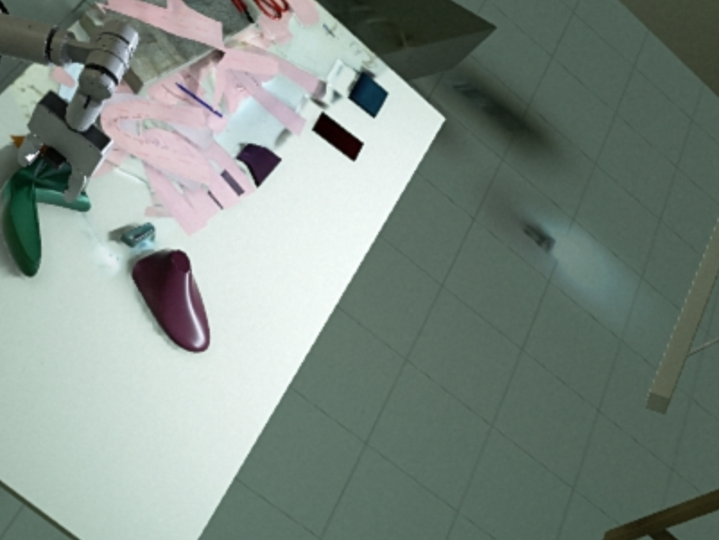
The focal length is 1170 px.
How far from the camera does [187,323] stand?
2.54 m

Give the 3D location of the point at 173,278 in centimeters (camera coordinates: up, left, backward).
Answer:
(-1.9, 40.6, -253.2)

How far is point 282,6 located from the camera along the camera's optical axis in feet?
10.55

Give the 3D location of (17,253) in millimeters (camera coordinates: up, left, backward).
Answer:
(33, 703, -2383)

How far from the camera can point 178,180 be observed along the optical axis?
107.93 inches

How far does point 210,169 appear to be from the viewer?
2815 millimetres

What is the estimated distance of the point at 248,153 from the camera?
2.89m

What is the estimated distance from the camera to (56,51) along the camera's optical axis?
6.748 feet

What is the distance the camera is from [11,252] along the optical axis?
239.4 cm

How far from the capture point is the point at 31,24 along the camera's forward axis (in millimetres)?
2072

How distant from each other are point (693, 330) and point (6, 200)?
1390 millimetres

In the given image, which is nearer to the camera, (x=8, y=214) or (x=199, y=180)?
(x=8, y=214)

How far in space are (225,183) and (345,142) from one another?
42.8 cm

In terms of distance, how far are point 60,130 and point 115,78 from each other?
0.22 m

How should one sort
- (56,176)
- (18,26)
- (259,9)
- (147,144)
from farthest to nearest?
(259,9) → (147,144) → (56,176) → (18,26)

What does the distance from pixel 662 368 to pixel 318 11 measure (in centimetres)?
164.9

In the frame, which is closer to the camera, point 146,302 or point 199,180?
point 146,302
